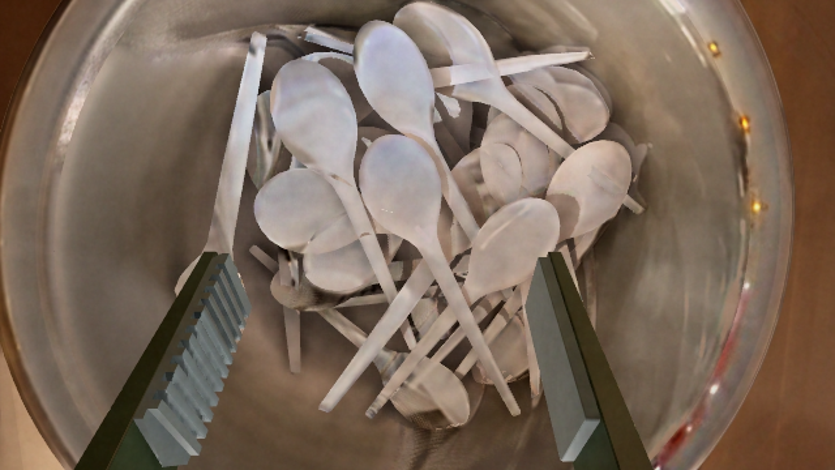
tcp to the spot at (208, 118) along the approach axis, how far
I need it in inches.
4.4 inches.
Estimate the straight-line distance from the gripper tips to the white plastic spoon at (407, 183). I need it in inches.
4.2 inches.
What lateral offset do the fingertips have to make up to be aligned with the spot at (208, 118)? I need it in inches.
3.7 inches left.
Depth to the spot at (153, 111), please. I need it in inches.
6.8 inches.
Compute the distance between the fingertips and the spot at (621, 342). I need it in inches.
6.7 inches.
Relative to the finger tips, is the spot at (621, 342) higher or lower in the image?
Lower.
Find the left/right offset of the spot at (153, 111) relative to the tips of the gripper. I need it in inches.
3.8 inches left.
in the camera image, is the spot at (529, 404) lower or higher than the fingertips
Lower.
